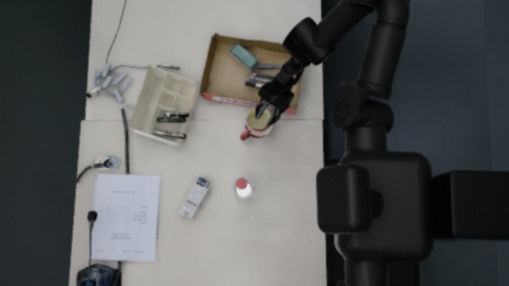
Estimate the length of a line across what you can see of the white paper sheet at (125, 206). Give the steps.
Physical span: about 28.2 cm
Edges: (124, 260), (127, 174)
Span in pixels = sqrt((127 - 124)^2 + (260 - 174)^2) = 86 px
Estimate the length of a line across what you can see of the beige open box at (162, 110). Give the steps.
Physical span: about 23.1 cm
Edges: (153, 138), (175, 74)
Span in pixels = sqrt((175 - 153)^2 + (138 - 74)^2) = 68 px
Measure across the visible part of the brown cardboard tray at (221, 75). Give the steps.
Physical span: about 23.5 cm
Edges: (239, 106), (250, 39)
Span in pixels = sqrt((250 - 239)^2 + (106 - 39)^2) = 68 px
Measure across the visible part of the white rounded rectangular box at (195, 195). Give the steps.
Physical span: about 13.8 cm
Edges: (185, 215), (205, 179)
Span in pixels = sqrt((205 - 185)^2 + (215 - 179)^2) = 41 px
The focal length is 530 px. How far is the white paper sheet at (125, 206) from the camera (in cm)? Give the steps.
Depth = focal length * physical span / span in pixels = 530 * 28.2 / 86 = 173.8 cm
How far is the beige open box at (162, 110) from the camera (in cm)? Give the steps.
Depth = focal length * physical span / span in pixels = 530 * 23.1 / 68 = 180.0 cm
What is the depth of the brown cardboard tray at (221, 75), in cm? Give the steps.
Depth = focal length * physical span / span in pixels = 530 * 23.5 / 68 = 183.2 cm
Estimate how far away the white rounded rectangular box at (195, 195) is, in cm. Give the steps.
Depth = focal length * physical span / span in pixels = 530 * 13.8 / 41 = 178.4 cm
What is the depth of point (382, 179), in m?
1.216
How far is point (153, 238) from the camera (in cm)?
176.1
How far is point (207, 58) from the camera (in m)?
1.811
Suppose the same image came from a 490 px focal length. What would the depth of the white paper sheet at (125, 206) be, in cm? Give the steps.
Depth = focal length * physical span / span in pixels = 490 * 28.2 / 86 = 160.7 cm
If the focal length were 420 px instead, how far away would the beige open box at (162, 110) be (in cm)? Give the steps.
Depth = focal length * physical span / span in pixels = 420 * 23.1 / 68 = 142.7 cm
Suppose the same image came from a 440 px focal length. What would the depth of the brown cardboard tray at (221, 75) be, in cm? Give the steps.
Depth = focal length * physical span / span in pixels = 440 * 23.5 / 68 = 152.1 cm
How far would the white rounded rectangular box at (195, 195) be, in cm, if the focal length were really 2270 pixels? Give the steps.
Depth = focal length * physical span / span in pixels = 2270 * 13.8 / 41 = 764.0 cm
